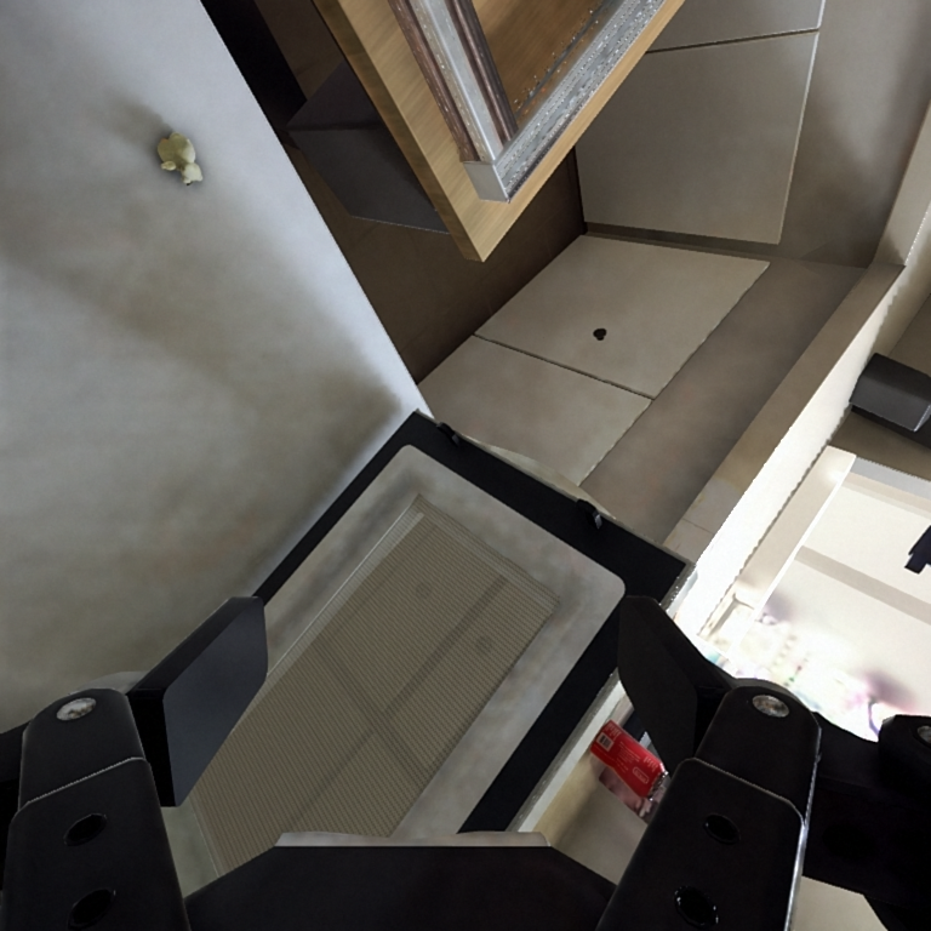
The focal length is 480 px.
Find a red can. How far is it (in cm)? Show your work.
Pixel: (615, 755)
Edges: (617, 774), (641, 745)
Size in pixels = √((641 - 617)² + (774 - 745)²) = 38 px
Actual size ≈ 6.2 cm
Depth = focal length · actual size / size in pixels = 480 · 6.2 / 38 = 78.3 cm
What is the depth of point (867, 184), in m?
1.032
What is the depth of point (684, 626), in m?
1.000
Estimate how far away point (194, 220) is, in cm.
30.6
